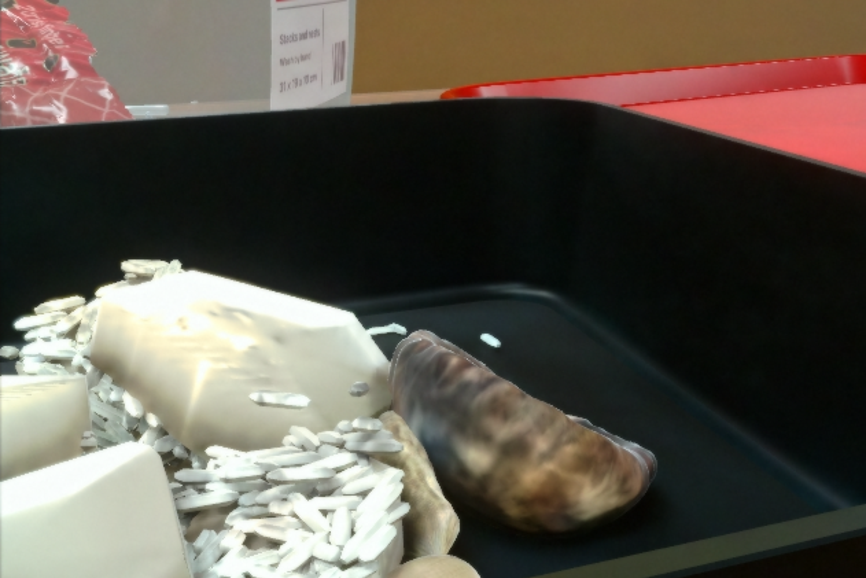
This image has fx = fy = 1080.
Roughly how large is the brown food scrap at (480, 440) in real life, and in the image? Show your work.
True size ≈ 3.5 cm
Opposite edges: (390, 391), (620, 516)
Size in pixels = √((620 - 390)² + (516 - 391)²) = 262 px
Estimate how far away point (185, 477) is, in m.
0.122
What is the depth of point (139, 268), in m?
0.175
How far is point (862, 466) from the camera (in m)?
0.141
